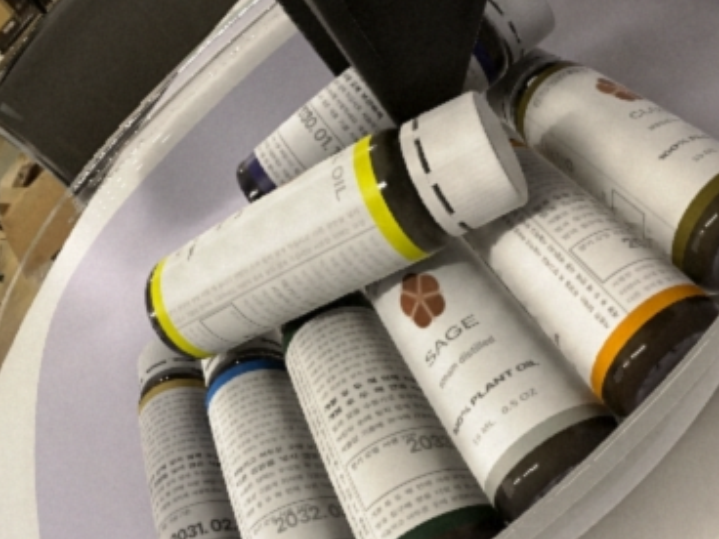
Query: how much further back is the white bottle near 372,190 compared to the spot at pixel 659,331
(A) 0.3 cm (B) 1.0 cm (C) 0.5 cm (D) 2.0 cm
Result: (D) 2.0 cm
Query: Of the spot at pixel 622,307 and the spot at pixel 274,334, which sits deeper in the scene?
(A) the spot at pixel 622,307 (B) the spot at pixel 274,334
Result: (B) the spot at pixel 274,334
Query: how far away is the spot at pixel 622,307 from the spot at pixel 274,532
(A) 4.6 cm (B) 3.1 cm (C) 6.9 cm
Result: (C) 6.9 cm
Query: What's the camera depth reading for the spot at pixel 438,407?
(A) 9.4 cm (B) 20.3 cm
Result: (A) 9.4 cm
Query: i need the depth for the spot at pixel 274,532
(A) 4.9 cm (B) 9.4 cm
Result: (B) 9.4 cm
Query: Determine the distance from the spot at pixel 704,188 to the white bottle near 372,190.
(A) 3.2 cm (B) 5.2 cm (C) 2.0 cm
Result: (B) 5.2 cm
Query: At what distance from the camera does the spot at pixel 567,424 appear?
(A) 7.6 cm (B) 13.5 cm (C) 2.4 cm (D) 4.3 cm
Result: (A) 7.6 cm
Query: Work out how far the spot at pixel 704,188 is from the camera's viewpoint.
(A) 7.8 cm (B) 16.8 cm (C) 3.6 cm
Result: (A) 7.8 cm
